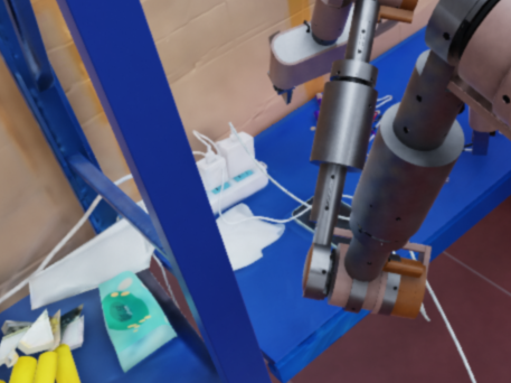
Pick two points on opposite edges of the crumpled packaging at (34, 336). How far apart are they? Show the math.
Real size ≈ 11.3 cm
Opposite edges: (0, 346), (83, 323)
Size in pixels = √((83 - 0)² + (346 - 323)²) = 86 px
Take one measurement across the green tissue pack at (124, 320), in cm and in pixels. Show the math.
Real size ≈ 7.6 cm
Opposite edges: (107, 331), (156, 302)
Size in pixels = √((156 - 107)² + (331 - 302)²) = 57 px
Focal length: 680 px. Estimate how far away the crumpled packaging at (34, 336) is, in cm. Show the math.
Depth = focal length × real size / size in pixels = 680 × 11.3 / 86 = 89.3 cm
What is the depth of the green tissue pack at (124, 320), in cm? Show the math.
Depth = focal length × real size / size in pixels = 680 × 7.6 / 57 = 90.7 cm
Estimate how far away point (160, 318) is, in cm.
92.1
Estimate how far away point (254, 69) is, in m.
1.170
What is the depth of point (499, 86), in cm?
39.1
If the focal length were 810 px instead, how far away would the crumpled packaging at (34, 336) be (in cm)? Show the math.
Depth = focal length × real size / size in pixels = 810 × 11.3 / 86 = 106.4 cm
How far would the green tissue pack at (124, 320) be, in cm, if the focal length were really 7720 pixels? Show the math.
Depth = focal length × real size / size in pixels = 7720 × 7.6 / 57 = 1029.3 cm
